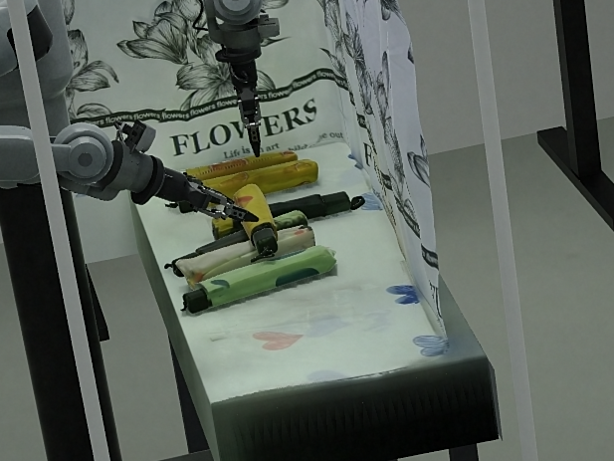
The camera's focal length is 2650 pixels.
Q1. How far is the dotted green sleeve @ [216, 288] from where the picture was taken (meters)? A rough figure will do. Just the number.
A1. 4.4

Q2. Estimate the distance between the camera and the black umbrella @ [260, 236]. (in meters) A rough figure will do. Just the number.
A2. 4.5

Q3. Work out how far the spot at [432, 435] is from the camera's viewpoint. (in meters) A rough figure will do. Just the number.
A3. 4.2

Q4. So how far away from us is the spot at [207, 173] in this picture (meters)? A rough figure will do. Just the number.
A4. 4.9

